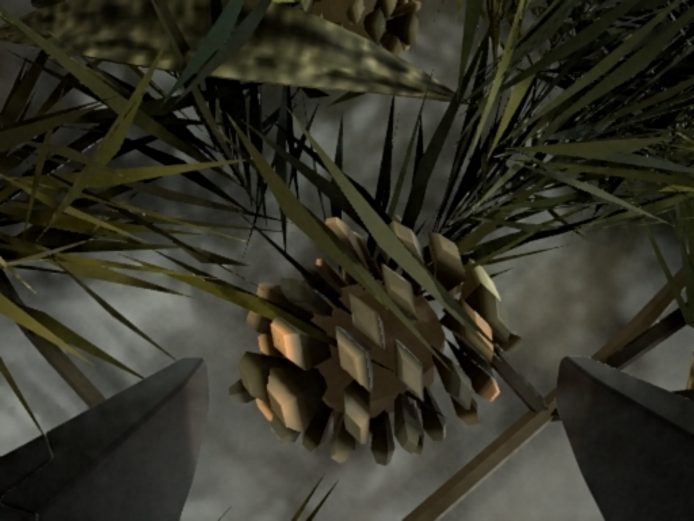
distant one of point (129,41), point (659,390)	point (129,41)
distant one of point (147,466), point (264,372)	point (264,372)
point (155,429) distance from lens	8.0 cm
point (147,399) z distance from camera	8.3 cm
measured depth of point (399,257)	9.2 cm
